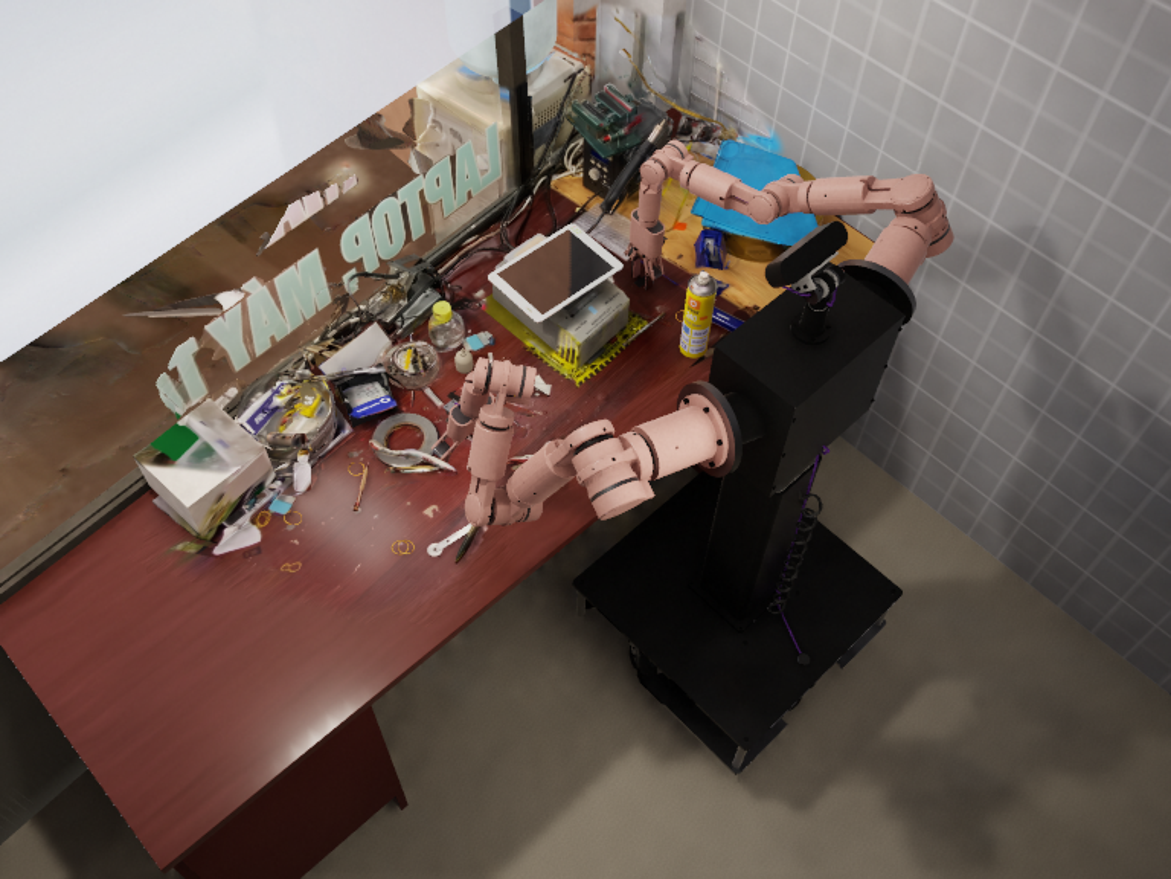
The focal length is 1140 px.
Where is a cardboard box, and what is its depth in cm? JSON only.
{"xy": [189, 479], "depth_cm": 220.4}
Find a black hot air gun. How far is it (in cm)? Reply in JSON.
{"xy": [647, 148], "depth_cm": 266.7}
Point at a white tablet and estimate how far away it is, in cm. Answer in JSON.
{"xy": [578, 263], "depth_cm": 248.2}
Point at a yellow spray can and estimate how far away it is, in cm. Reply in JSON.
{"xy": [702, 316], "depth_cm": 244.3}
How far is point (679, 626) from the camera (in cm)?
266.7
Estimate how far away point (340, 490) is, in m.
2.348
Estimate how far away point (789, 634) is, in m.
2.661
